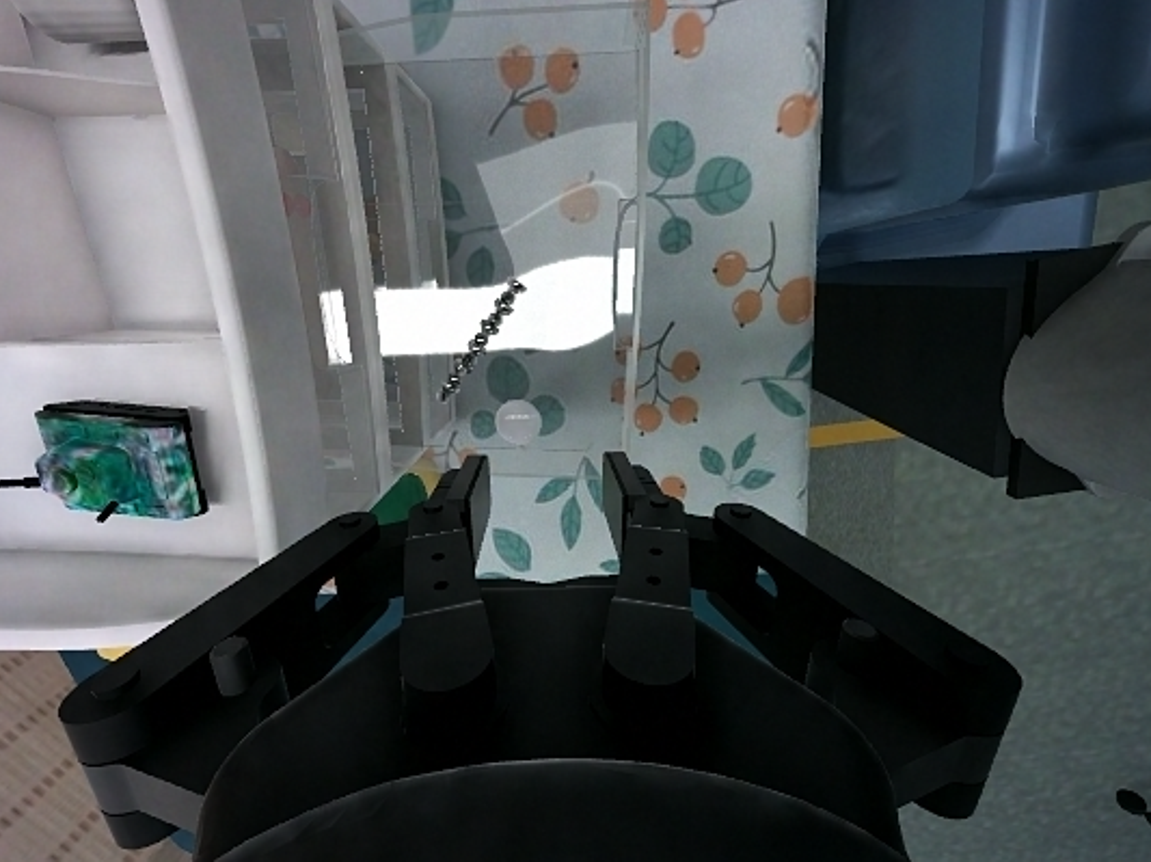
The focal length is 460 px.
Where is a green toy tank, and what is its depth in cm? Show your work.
Pixel: (158, 480)
Endpoints: (69, 509), (78, 399)
Apparent size = sqrt((78 - 69)**2 + (509 - 399)**2) = 110 px
True size ~ 3.6 cm
Distance = focal length * true size / apparent size = 460 * 3.6 / 110 = 15.1 cm
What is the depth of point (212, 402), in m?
0.15
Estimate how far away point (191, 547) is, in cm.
17.0
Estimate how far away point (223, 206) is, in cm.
11.4
